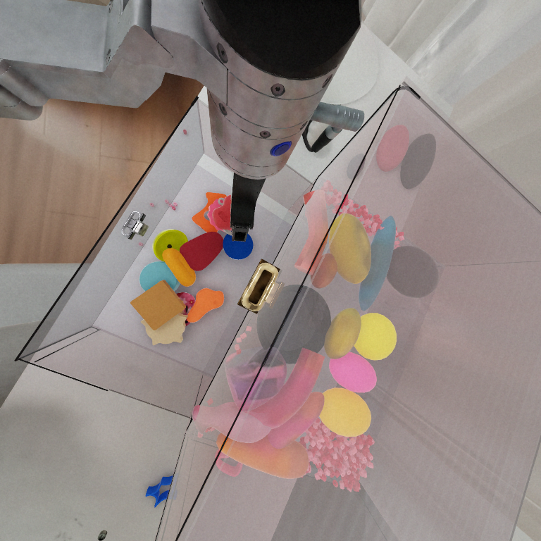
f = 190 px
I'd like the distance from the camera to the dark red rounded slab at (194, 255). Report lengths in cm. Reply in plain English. 30.3 centimeters, roughly.
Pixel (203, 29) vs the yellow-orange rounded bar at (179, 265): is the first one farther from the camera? nope
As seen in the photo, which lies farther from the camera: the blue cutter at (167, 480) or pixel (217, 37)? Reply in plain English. It would be the blue cutter at (167, 480).
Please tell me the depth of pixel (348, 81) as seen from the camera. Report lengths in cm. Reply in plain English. The depth is 40.0 centimeters.
